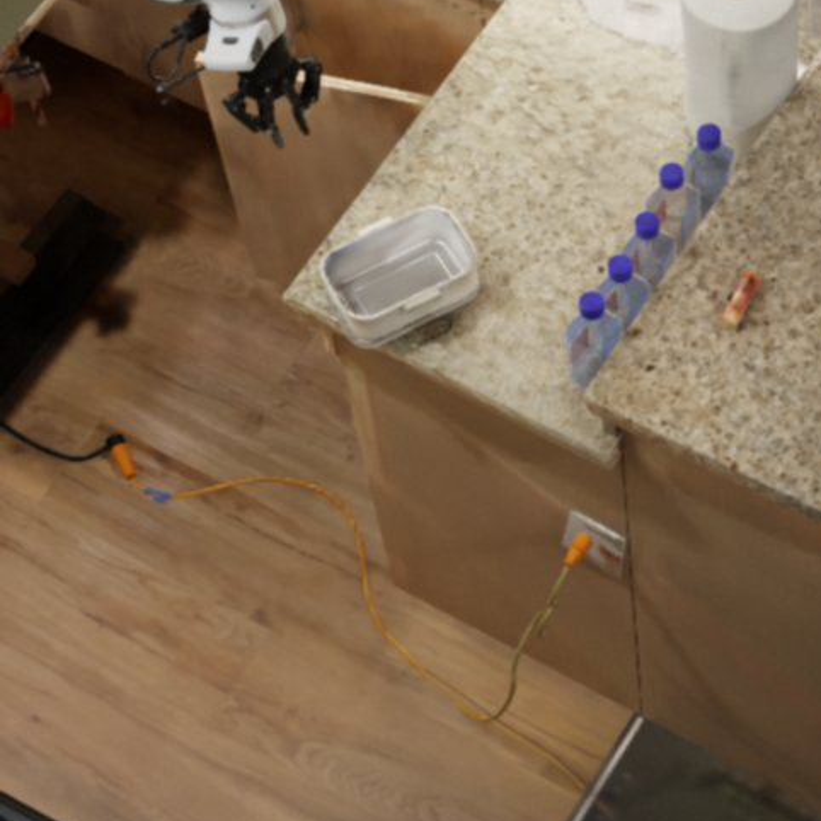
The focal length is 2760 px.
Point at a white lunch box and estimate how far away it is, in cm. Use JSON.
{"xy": [368, 297], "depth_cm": 357.7}
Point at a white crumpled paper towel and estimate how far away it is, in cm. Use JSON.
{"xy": [639, 2], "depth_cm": 382.9}
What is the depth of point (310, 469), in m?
4.450
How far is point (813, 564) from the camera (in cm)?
345.4
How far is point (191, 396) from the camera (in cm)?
453.7
